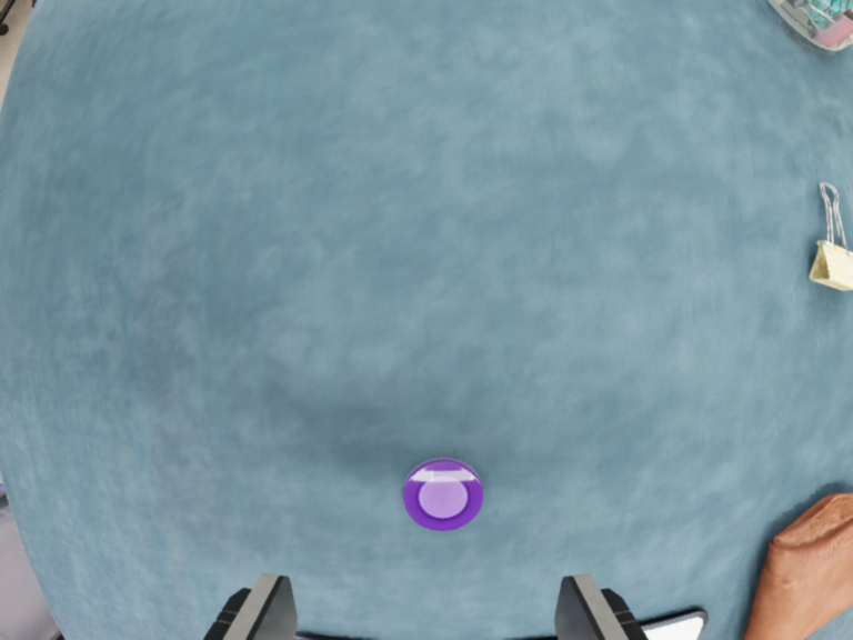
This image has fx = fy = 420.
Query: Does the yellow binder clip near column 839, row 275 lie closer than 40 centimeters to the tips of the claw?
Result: yes
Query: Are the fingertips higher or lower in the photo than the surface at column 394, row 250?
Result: lower
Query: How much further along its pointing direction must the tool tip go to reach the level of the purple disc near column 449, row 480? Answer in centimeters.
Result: 5.0
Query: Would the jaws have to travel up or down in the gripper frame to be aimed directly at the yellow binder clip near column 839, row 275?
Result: up
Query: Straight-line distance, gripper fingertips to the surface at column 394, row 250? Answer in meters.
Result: 0.115
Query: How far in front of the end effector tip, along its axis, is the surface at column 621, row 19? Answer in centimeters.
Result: 5.7
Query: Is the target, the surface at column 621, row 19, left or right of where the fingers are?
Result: right
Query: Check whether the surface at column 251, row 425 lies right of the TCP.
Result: no
